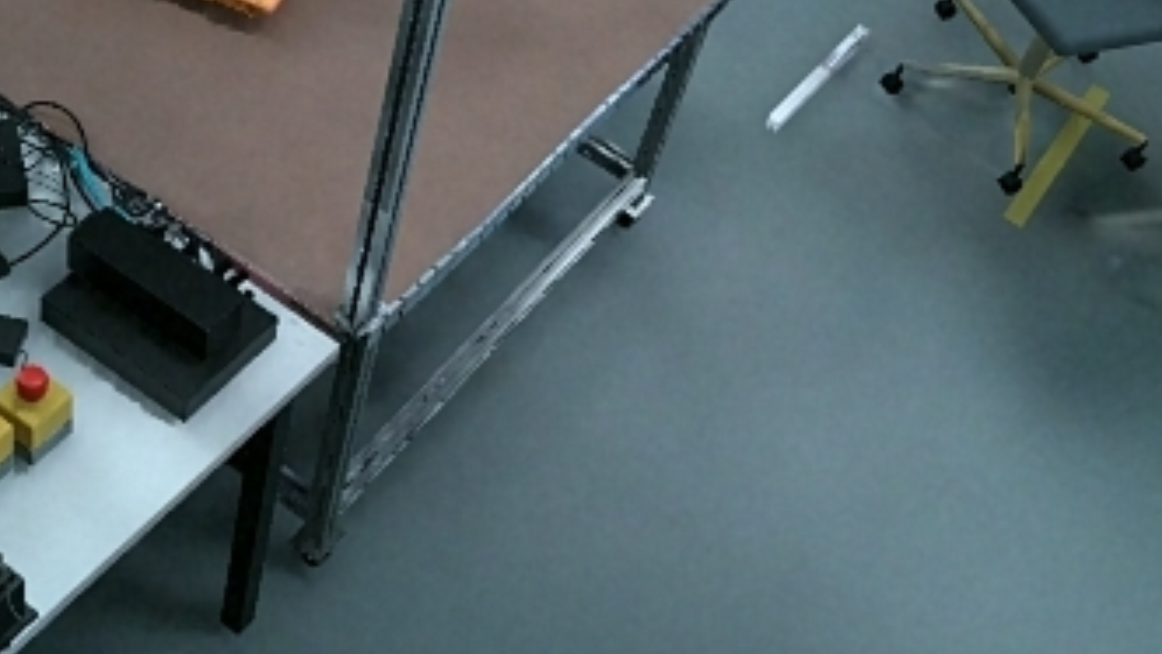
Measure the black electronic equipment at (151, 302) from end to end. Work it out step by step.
True size ≈ 28.4 cm
Edges: (66, 241), (244, 369)
Size in the image = sqrt((244 - 66)^2 + (369 - 241)^2) = 219 px
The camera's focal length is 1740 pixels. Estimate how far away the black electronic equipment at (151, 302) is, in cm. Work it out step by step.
Depth = focal length * true size / size in the image = 1740 * 28.4 / 219 = 225.6 cm
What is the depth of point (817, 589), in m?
3.148
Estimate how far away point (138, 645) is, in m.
2.797
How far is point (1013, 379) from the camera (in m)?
3.604
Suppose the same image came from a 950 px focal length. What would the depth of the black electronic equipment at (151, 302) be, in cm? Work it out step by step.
Depth = focal length * true size / size in the image = 950 * 28.4 / 219 = 123.2 cm
